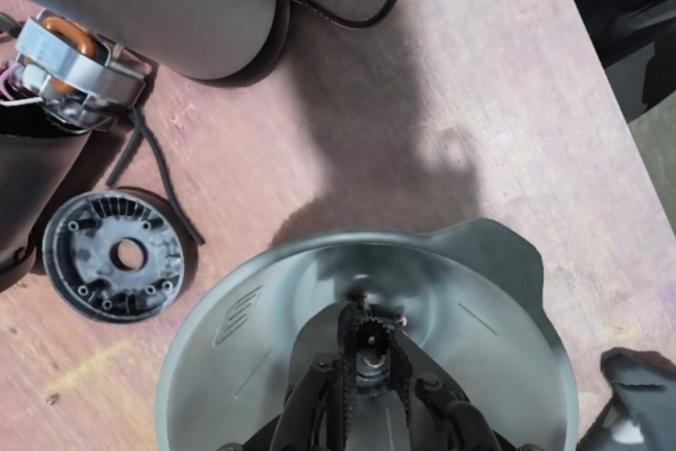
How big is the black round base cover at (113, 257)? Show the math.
Physical size ≈ 11.0 cm
Endpoints: (42, 257), (195, 257)
Apparent size = 195 − 42 = 153 px
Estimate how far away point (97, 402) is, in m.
0.21
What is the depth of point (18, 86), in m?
0.14
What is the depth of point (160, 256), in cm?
18.7
